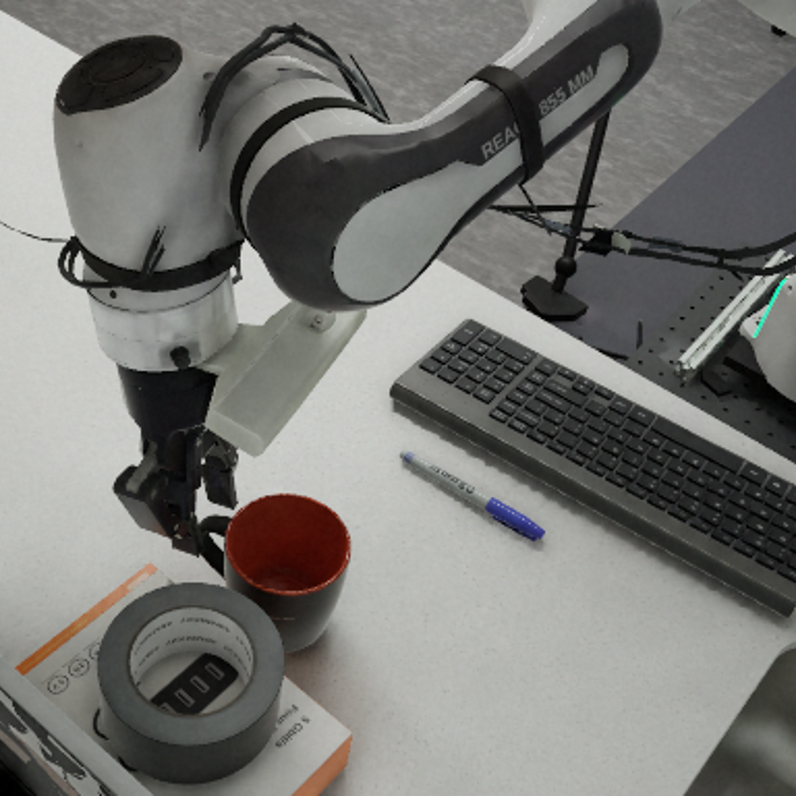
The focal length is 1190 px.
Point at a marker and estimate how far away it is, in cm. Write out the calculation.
Position in the image: (459, 488)
Edge pixels: (400, 453), (486, 502)
Size in pixels = sqrt((486 - 400)^2 + (502 - 453)^2) = 99 px
Physical size: about 8.4 cm
Depth = focal length * physical size / size in pixels = 1190 * 8.4 / 99 = 101.0 cm
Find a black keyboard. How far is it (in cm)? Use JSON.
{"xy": [548, 403], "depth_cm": 103.4}
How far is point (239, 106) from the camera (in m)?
0.649
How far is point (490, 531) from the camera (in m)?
0.951
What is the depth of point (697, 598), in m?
0.922
